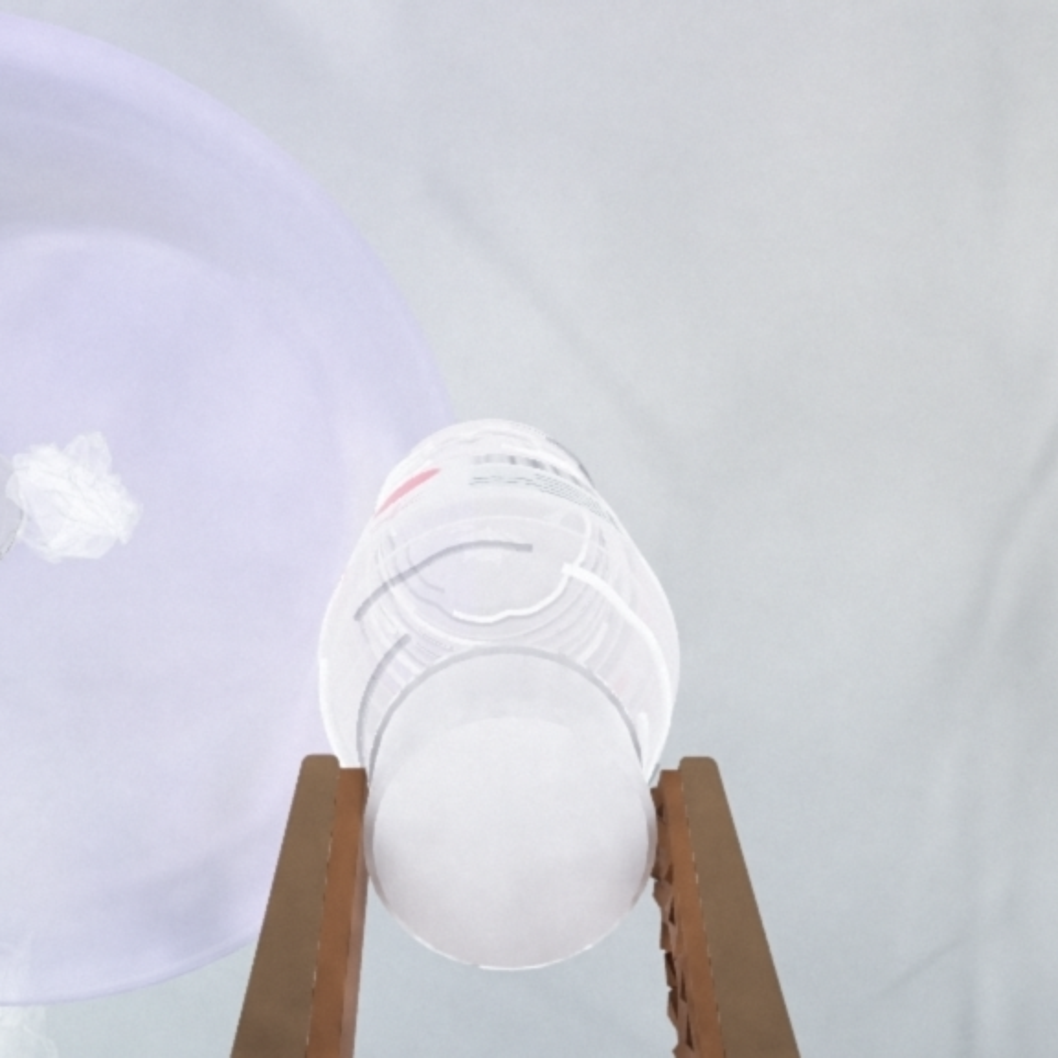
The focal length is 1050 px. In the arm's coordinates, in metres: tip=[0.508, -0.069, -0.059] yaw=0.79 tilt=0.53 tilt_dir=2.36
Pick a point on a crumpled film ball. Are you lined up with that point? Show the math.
Crumpled film ball: pixel (83, 478)
Going straight down, the gripper lands at: (506, 772)
Offset right in the image ≈ -0.155 m
Offset up in the image ≈ -0.013 m, ignoring height (the point only appears above the landing spot because of the viewpoint)
Image right, in the arm's axes = (cos(yaw), sin(yaw)) = (cos(0.79), sin(0.79)) = (0.704, 0.710)
Image up, in the arm's axes = (-sin(yaw), cos(yaw)) = (-0.710, 0.704)
Move = offset right × image right + offset up × image up = -0.155 × (0.704, 0.710) + (-0.013) × (-0.710, 0.704) = (-0.100, -0.119) m
Goal = tip + move = (0.508, -0.069) + (-0.100, -0.119) = (0.408, -0.188) m
Length of the move = √((-0.100)² + (-0.119)²) = 0.155 m
Lined up (within 0.02 m)? 0.155 ≥ 0.02, so no
